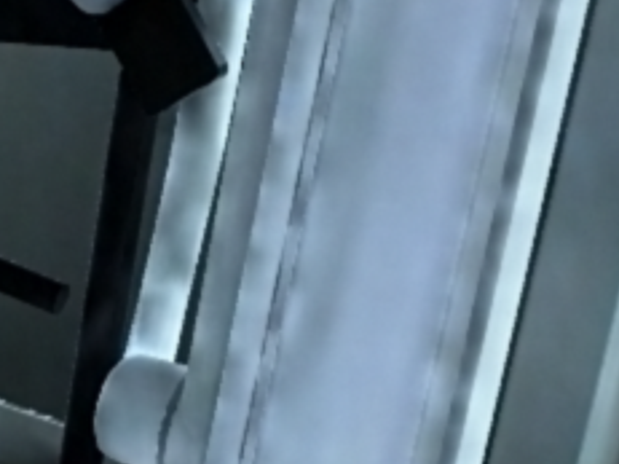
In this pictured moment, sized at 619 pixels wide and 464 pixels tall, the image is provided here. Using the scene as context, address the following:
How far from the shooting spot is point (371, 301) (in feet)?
1.220

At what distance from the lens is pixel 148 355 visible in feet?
1.380

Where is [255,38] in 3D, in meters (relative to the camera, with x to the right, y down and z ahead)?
(-0.010, -0.036, 0.385)

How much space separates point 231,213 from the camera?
1.291ft

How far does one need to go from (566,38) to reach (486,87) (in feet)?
0.102

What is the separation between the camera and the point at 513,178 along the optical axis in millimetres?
373

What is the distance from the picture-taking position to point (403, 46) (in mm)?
360

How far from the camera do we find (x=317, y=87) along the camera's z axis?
0.367 m

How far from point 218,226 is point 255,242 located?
0.069ft

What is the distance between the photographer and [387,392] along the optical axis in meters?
0.374

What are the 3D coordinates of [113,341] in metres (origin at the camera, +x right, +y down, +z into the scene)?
(-0.188, 0.106, 1.974)

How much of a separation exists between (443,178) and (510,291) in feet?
0.139

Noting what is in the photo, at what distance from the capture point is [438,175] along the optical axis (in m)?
0.363

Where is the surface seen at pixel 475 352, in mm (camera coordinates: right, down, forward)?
(30, 22, 383)

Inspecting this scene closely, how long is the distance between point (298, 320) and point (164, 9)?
0.330ft

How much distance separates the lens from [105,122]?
2.452m
